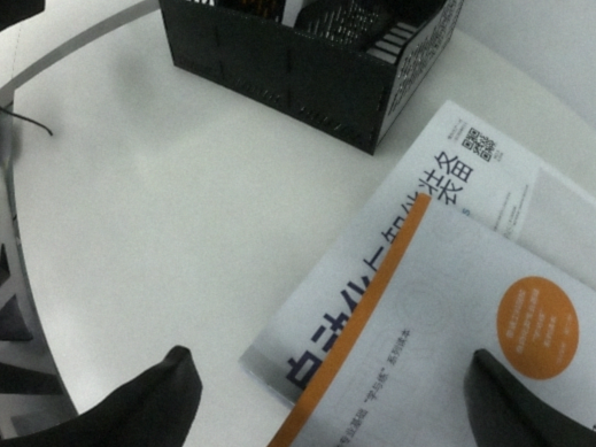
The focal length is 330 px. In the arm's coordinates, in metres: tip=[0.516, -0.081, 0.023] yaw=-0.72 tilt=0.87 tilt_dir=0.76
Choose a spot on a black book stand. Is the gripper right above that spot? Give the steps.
Black book stand: at (203, 36)
Spot straight below the gripper: (327, 379)
Error right in the image ≈ -0.121 m
Error up in the image ≈ 0.257 m
Image right, in the arm's axes = (cos(yaw), sin(yaw)) = (cos(-0.72), sin(-0.72)) = (0.752, -0.659)
Image up, in the arm's axes = (-sin(yaw), cos(yaw)) = (0.659, 0.752)
Move = error right × image right + error up × image up = -0.121 × (0.752, -0.659) + 0.257 × (0.659, 0.752) = (0.078, 0.273) m
Goal = tip + move = (0.516, -0.081) + (0.078, 0.273) = (0.594, 0.192) m
Distance to move = √(0.078² + 0.273²) = 0.284 m
Lined up (within 0.02 m)? 0.284 ≥ 0.02, so no
